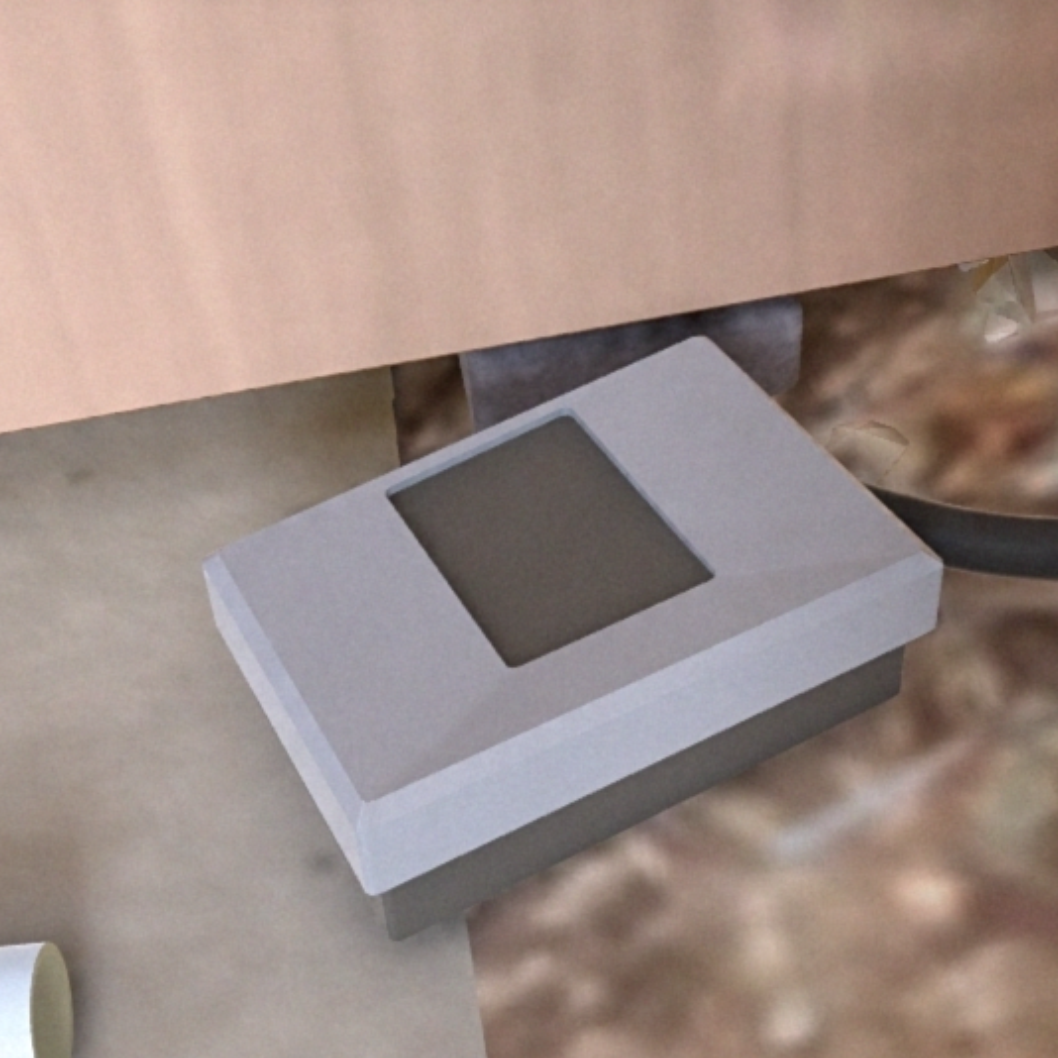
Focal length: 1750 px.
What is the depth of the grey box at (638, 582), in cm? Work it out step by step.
True span ≈ 12.5 cm
Edges: (287, 756), (853, 476)
Span in pixels = √((853 - 287)² + (756 - 476)²) = 631 px
Distance = focal length · true span / span in pixels = 1750 · 12.5 / 631 = 34.7 cm
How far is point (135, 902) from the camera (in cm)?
34.8
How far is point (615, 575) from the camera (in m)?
0.341
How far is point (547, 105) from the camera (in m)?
0.368
